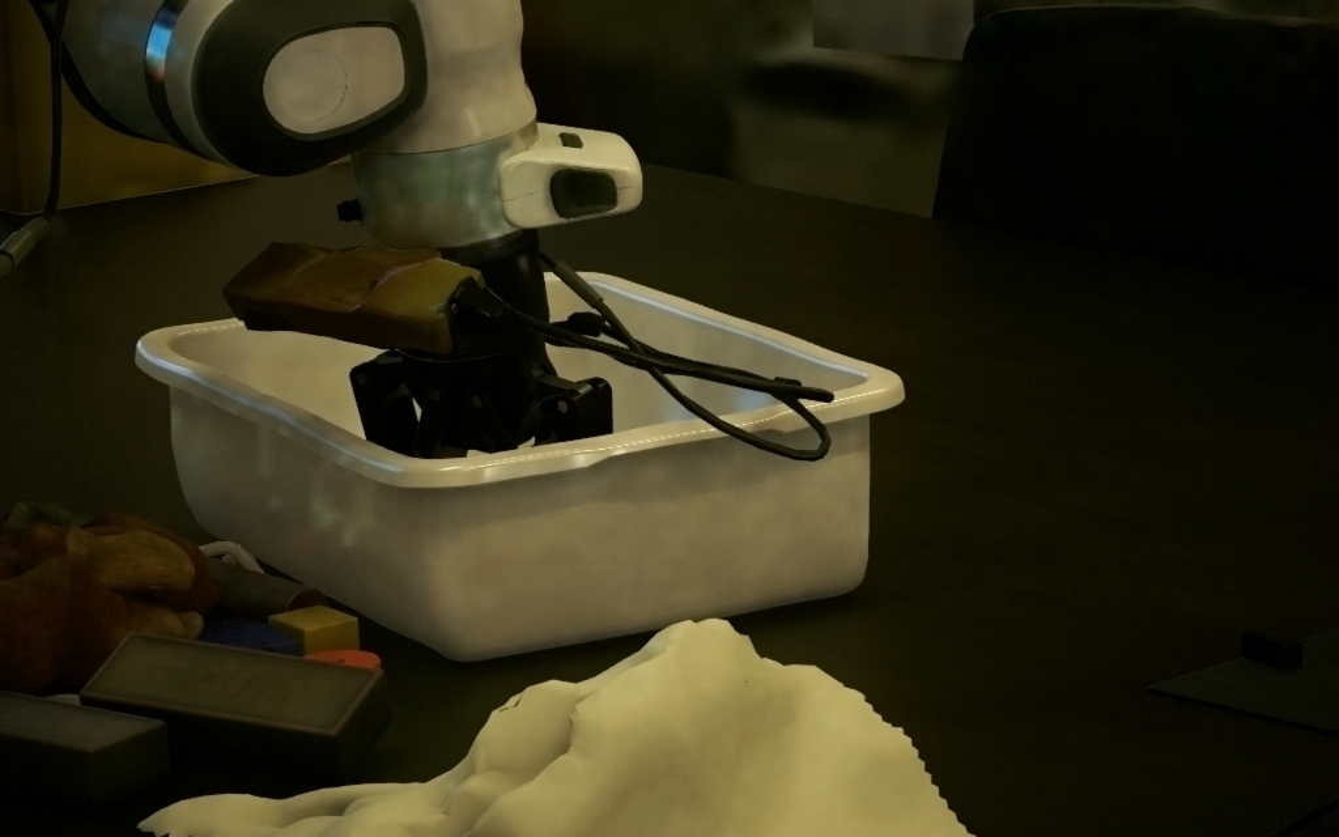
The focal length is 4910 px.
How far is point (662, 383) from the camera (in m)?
2.221
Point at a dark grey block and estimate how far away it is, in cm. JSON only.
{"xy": [212, 709], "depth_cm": 208.8}
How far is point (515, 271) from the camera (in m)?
2.256
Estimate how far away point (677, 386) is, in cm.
248.6
